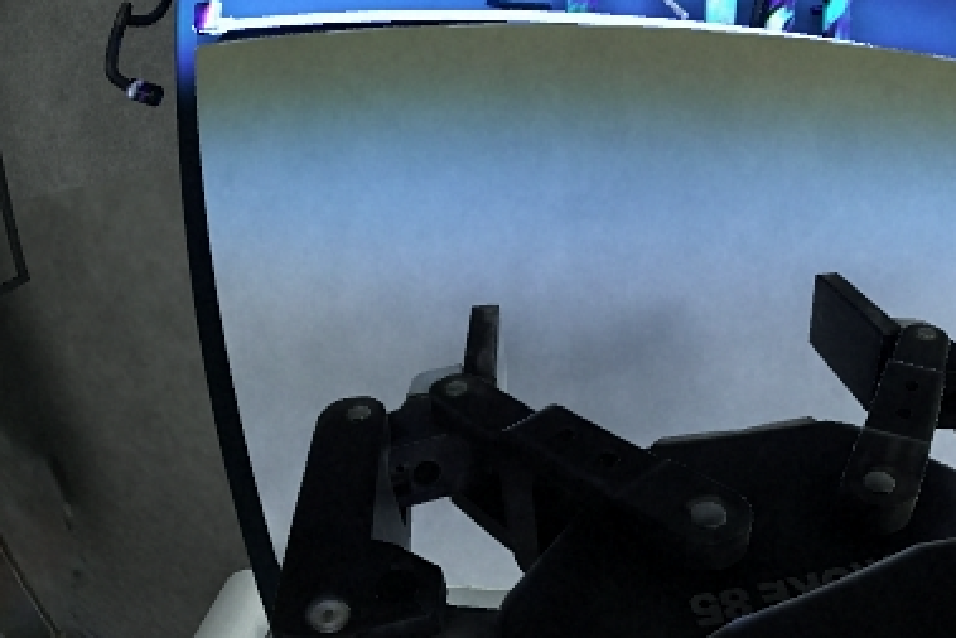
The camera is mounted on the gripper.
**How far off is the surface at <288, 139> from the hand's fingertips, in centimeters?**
Estimated at 14.5 centimeters.

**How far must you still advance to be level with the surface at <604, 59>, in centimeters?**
6.1 centimeters from the fingertips.

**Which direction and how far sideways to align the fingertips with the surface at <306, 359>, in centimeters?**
From here, 12.5 centimeters left.

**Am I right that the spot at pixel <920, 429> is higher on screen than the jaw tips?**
No.

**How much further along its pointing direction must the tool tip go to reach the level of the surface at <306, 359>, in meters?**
Approximately 0.062 meters.

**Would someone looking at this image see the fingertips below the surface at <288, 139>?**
Yes.

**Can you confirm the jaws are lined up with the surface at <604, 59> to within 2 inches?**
No.

